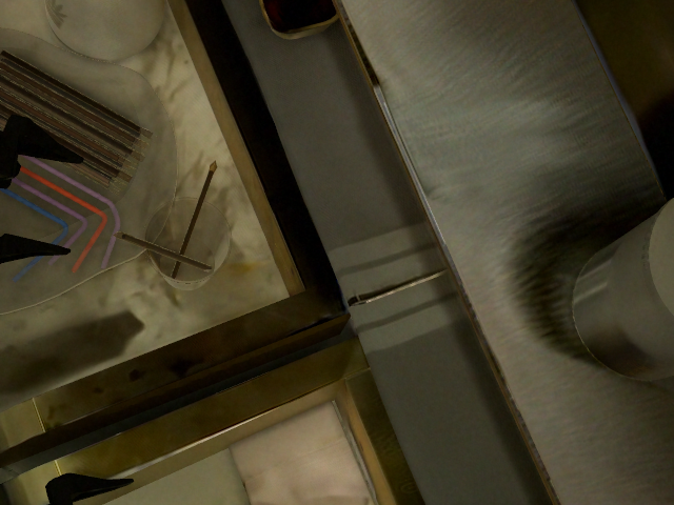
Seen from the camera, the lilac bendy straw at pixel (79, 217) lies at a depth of 1.49 m.
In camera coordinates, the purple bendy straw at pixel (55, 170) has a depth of 1.50 m.
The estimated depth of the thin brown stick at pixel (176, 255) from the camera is 1.42 m.
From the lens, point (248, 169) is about 1.46 m away.
